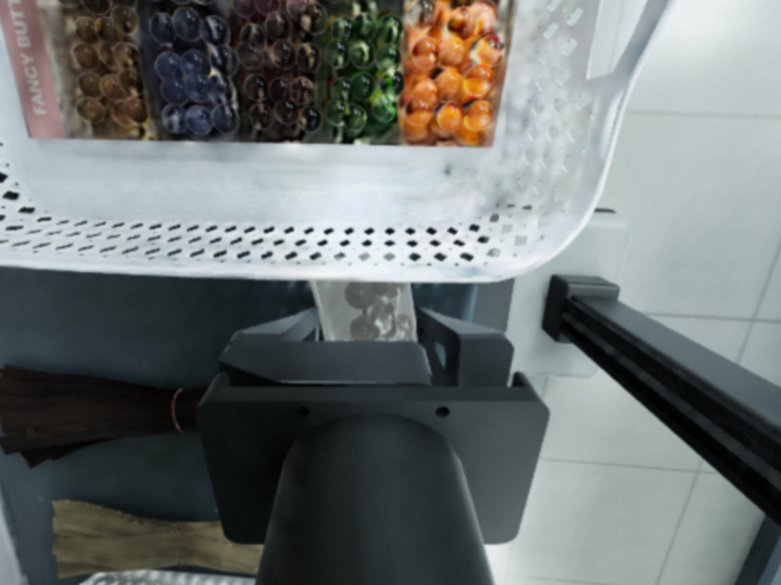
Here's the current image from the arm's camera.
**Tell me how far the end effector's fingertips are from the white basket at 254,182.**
approximately 105 mm

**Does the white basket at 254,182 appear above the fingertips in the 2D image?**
yes

